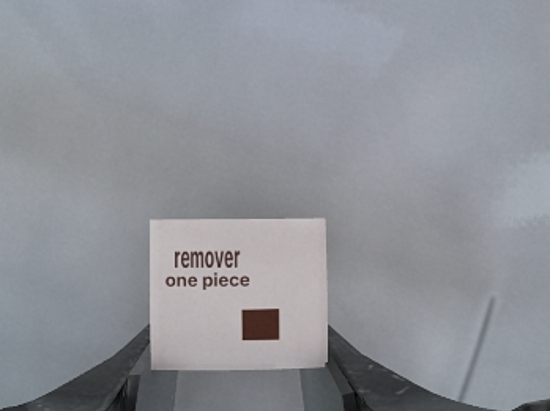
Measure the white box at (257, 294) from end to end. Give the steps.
Real size ~ 3.6 cm
Endpoints: (150, 294), (327, 294)
Apparent size = 327 - 150 = 177 px
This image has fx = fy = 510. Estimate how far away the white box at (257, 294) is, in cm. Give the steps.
Depth = focal length * real size / apparent size = 510 * 3.6 / 177 = 10.4 cm
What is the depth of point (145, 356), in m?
0.10
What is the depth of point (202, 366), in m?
0.10
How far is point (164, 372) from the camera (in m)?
0.12
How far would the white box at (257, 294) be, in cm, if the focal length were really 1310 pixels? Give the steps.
Depth = focal length * real size / apparent size = 1310 * 3.6 / 177 = 26.6 cm
